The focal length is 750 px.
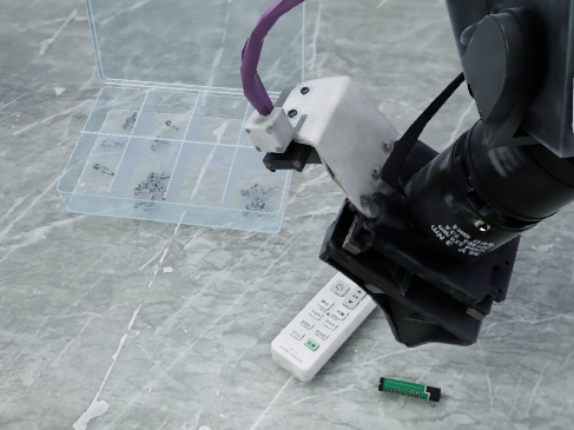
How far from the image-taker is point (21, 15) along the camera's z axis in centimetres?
83.8

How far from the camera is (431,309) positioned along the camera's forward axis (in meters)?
0.411

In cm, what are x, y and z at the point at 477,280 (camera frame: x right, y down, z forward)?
(10.2, 3.5, 40.2)

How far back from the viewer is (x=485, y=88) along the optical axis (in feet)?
0.931

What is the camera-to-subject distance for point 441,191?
1.216 feet

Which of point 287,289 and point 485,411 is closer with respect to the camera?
point 485,411

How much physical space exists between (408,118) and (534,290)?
0.212 meters

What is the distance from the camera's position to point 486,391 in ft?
1.762

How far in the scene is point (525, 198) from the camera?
1.108ft

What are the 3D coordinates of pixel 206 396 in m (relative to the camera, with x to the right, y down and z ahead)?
(-0.058, 0.131, 0.541)

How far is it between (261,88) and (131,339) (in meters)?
0.283

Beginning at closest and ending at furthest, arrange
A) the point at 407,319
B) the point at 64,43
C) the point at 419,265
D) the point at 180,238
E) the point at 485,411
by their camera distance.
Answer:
the point at 419,265
the point at 407,319
the point at 485,411
the point at 180,238
the point at 64,43

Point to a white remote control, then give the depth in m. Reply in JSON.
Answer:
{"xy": [321, 333], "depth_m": 0.546}

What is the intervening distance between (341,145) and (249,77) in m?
0.068

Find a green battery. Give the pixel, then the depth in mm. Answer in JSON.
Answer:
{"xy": [410, 388], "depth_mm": 529}

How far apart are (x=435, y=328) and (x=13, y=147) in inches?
17.64

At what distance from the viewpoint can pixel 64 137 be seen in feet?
2.343

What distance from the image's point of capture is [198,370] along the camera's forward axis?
554 millimetres

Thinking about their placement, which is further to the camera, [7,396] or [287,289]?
[287,289]
